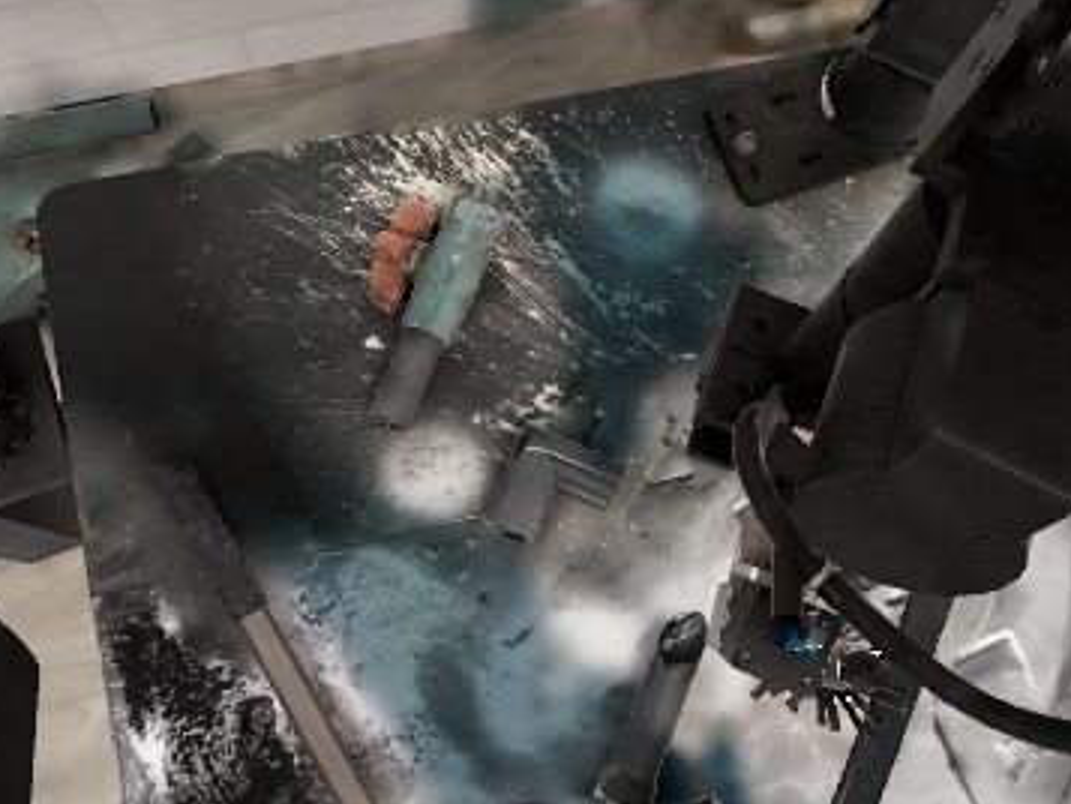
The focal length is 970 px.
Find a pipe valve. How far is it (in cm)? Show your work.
Location: (481, 217)
Opposite edges: (372, 273), (461, 317)
Size in pixels = sqrt((461 - 372)**2 + (317 - 273)**2) = 99 px
Physical size ~ 5.6 cm
Depth = focal length * physical size / size in pixels = 970 * 5.6 / 99 = 54.9 cm
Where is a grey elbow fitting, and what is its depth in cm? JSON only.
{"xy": [553, 466], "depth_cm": 50.0}
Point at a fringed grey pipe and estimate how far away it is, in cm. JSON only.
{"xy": [865, 679], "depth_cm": 44.7}
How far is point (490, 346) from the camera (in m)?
0.541
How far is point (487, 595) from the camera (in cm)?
51.2
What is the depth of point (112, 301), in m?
0.540
